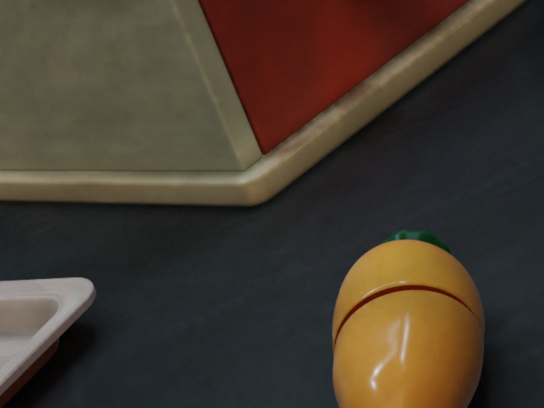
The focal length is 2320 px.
Operator: What's the camera's distance to the surface at <335, 232>?
Robot: 68.5 cm.
Operator: I'm wondering how far the surface at <197, 118> is from the surface at <14, 189>.
Robot: 11.0 cm.
Operator: Determine the distance from the surface at <335, 232> to the surface at <402, 18>.
Robot: 11.9 cm.
Operator: What depth does the camera see the surface at <14, 189> at?
Robot: 81.7 cm.
